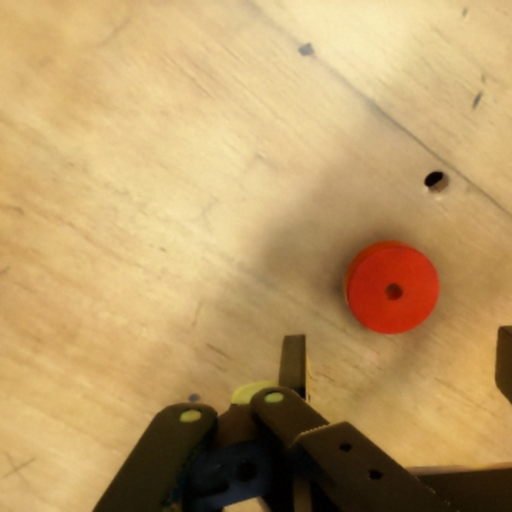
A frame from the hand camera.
For a 60 millimeters opening, is the red disc narrow enough? Format: JSON
Answer:
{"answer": true}
Work out how far the red disc is from the camera's viewpoint. Answer in millimetres. Format: JSON
Answer:
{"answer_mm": 193}
